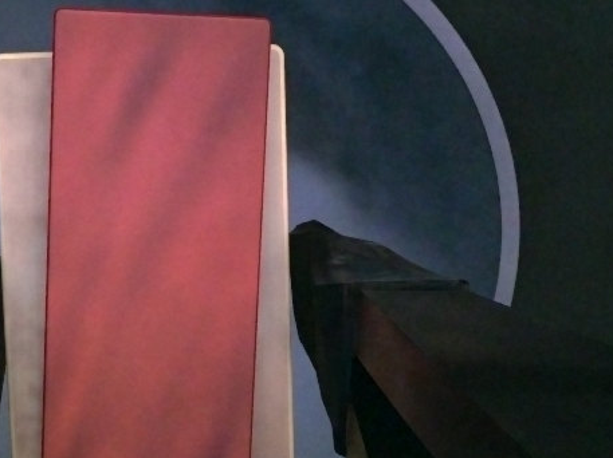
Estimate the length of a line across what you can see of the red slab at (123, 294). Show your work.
True size ≈ 2.4 cm
Edge pixels: (45, 292), (258, 298)
Size in pixels = √((258 - 45)² + (298 - 292)²) = 213 px
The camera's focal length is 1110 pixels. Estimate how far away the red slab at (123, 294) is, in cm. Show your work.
Distance from the camera = focal length · true size / size in pixels = 1110 · 2.4 / 213 = 12.5 cm
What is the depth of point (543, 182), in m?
0.251
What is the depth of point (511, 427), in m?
0.083
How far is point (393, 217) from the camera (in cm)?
24.1
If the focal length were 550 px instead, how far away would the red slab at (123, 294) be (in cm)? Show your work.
Distance from the camera = focal length · true size / size in pixels = 550 · 2.4 / 213 = 6.2 cm
